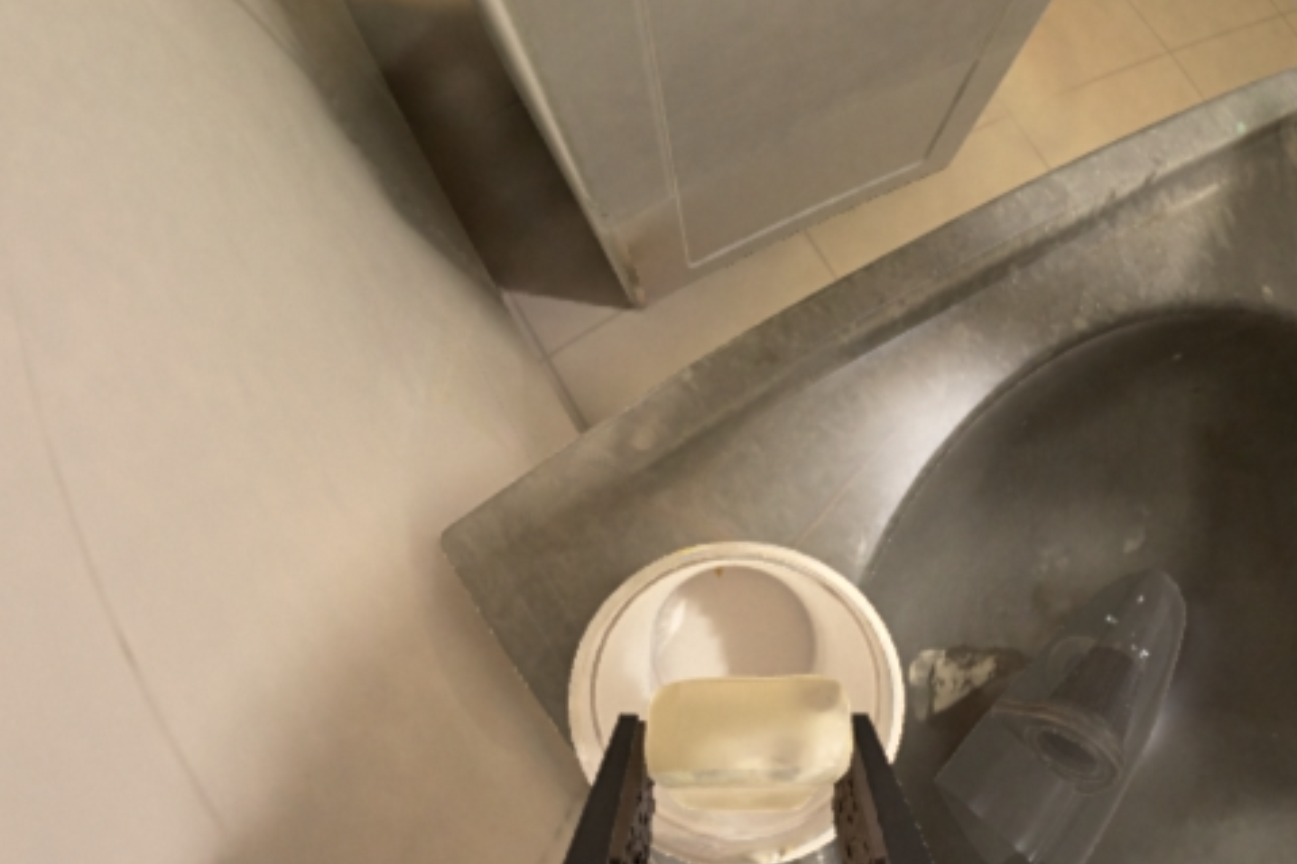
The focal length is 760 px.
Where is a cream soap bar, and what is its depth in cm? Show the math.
Location: (735, 767)
Endpoints: (644, 743), (852, 743)
Size in the image = 852 - 644 = 208 px
True size ≈ 3.7 cm
Distance from the camera = focal length × true size / size in the image = 760 × 3.7 / 208 = 13.5 cm
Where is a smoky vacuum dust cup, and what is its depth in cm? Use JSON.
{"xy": [1019, 784], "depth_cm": 44.0}
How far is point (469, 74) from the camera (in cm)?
111.5
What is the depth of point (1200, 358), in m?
0.413
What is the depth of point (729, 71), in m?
0.583
